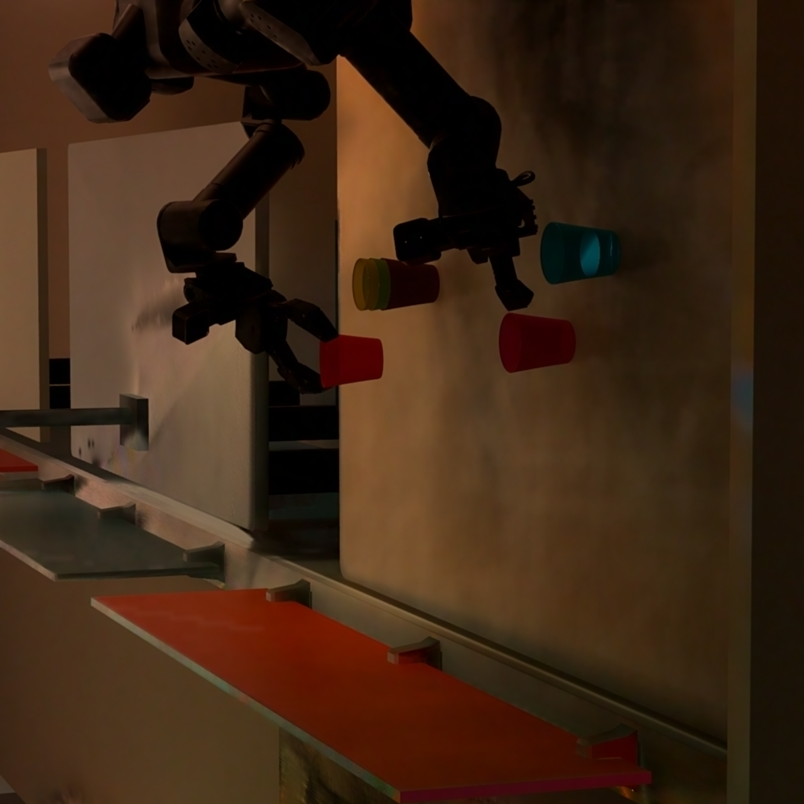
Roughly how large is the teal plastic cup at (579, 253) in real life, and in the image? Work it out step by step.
Real span ≈ 10.7 cm
Edge pixels: (540, 253), (620, 253)
Apparent span = 620 − 540 = 80 px
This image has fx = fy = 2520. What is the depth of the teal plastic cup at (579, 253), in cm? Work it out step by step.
Distance from the camera = focal length × real span ÷ apparent span = 2520 × 10.7 ÷ 80 = 337.1 cm
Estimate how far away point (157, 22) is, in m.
3.27
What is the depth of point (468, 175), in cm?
285.3
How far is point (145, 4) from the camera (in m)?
3.31
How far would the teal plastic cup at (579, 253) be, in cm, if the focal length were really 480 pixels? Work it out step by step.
Distance from the camera = focal length × real span ÷ apparent span = 480 × 10.7 ÷ 80 = 64.2 cm
